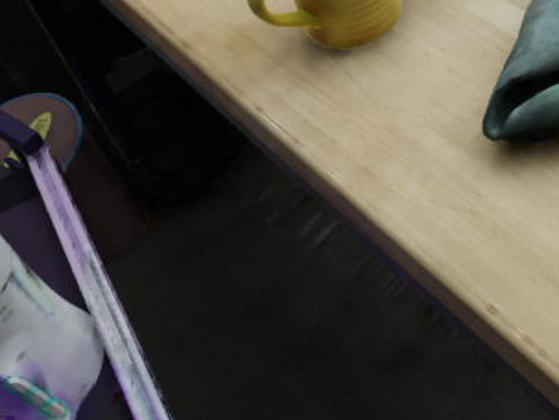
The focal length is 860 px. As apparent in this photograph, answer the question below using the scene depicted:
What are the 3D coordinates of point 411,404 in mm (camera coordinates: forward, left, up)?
(1502, -232, -340)

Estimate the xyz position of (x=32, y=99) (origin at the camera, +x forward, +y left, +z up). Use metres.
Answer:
(1.926, 0.531, 0.240)

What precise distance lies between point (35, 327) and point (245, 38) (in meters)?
0.290

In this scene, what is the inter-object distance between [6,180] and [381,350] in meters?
0.815

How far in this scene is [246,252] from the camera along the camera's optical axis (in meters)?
1.831

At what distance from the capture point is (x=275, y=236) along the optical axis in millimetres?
1837

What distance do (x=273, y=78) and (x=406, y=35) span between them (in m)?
0.109

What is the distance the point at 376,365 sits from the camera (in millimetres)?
1571

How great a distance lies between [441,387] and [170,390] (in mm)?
516

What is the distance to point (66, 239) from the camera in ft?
2.860

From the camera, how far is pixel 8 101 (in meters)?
1.944

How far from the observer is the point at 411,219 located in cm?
54.7

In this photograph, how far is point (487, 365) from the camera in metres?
1.505

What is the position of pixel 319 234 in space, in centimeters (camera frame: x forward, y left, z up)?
(180.5, -8.6, -5.2)

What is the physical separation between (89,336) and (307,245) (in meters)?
1.030

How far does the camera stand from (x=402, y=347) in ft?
5.179

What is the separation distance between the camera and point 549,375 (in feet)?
1.501
